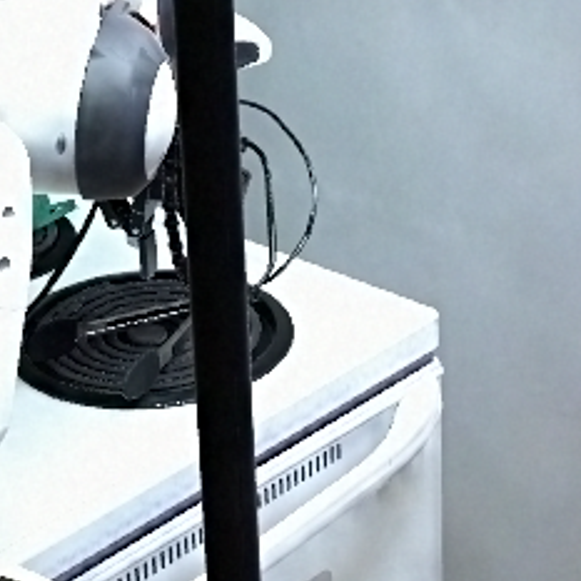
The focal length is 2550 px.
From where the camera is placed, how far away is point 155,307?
7.153 feet

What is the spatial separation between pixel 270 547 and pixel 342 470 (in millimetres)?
166

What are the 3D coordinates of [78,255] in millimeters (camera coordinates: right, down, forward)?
(-193, -32, 2333)

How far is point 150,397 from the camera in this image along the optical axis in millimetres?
2084

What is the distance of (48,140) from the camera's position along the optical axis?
1.475m

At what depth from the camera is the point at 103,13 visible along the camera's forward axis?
1.509 m

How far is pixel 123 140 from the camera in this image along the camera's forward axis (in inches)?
57.98

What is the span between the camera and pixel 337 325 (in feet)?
7.200

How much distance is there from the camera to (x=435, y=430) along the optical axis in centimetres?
224.7

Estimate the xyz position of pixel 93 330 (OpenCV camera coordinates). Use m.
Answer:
(-0.167, 0.034, 2.161)

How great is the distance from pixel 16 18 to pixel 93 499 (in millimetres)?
554

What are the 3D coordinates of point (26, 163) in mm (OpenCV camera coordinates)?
(-148, -71, 1436)

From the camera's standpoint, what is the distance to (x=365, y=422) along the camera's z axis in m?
2.161

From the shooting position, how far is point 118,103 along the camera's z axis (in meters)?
1.468
